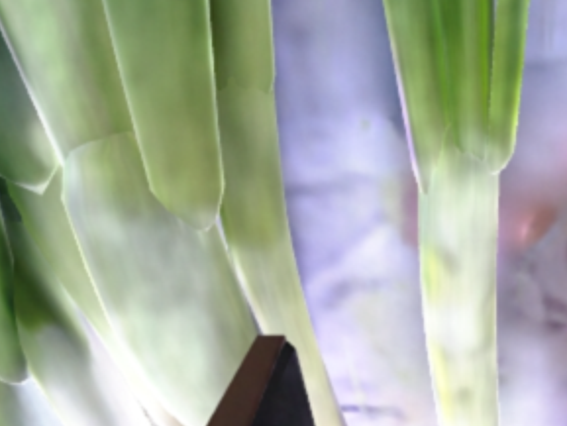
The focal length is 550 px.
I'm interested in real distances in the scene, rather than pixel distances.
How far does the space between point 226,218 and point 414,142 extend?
5.6 cm

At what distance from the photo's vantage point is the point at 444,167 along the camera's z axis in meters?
0.139

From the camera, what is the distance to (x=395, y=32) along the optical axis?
12.5cm

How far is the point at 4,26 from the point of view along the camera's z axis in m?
0.107

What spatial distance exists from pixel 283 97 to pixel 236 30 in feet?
0.140

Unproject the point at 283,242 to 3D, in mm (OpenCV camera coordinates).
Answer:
(2, 9, 169)

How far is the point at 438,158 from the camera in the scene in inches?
5.49

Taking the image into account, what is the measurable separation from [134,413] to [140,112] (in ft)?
0.383

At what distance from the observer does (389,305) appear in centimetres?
19.8

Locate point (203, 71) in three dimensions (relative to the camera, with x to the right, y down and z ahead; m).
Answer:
(-0.012, -0.024, 0.102)

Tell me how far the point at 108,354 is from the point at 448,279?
0.330ft

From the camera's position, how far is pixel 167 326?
12.9cm

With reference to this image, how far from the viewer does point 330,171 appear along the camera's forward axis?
0.180m

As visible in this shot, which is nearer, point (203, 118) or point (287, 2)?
point (203, 118)

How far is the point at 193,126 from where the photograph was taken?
10.7 centimetres

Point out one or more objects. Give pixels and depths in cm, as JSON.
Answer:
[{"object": "green onion", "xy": [444, 63], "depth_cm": 13.0}]
